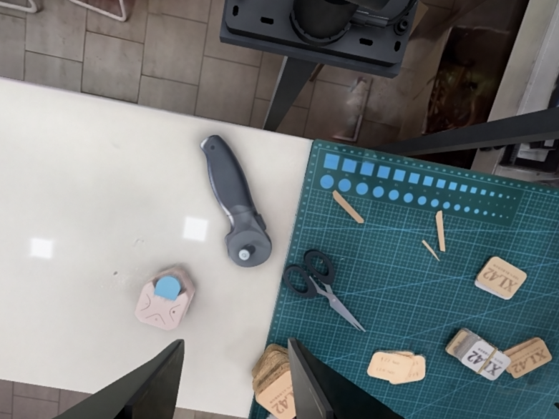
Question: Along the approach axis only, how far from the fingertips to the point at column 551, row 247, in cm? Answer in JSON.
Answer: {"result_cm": 16.0}

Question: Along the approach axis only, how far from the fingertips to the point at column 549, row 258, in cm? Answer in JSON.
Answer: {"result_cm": 16.5}

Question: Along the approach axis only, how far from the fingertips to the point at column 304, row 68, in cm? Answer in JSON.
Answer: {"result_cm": 15.1}

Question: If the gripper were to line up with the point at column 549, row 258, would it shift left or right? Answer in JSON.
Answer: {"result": "right"}

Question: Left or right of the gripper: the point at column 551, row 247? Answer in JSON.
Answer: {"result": "right"}

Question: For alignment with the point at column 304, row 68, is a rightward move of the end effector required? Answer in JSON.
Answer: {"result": true}

